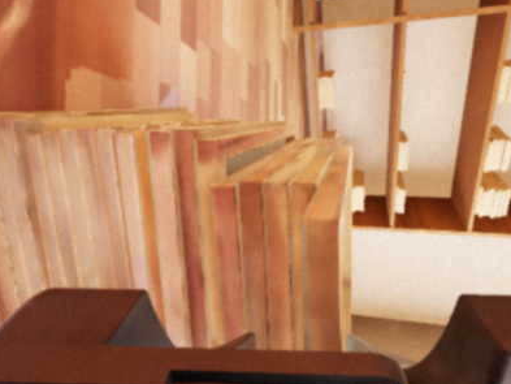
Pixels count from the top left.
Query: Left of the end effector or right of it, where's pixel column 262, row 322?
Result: left
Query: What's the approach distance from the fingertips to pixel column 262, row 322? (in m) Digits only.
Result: 0.016
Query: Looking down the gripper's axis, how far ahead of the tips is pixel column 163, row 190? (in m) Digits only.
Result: 0.045
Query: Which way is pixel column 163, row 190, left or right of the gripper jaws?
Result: left
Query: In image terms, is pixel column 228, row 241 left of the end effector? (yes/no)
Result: yes
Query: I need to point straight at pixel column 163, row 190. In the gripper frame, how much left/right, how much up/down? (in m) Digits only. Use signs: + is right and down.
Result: (-0.079, -0.057)
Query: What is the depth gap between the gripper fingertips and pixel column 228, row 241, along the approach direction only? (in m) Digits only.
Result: 0.027
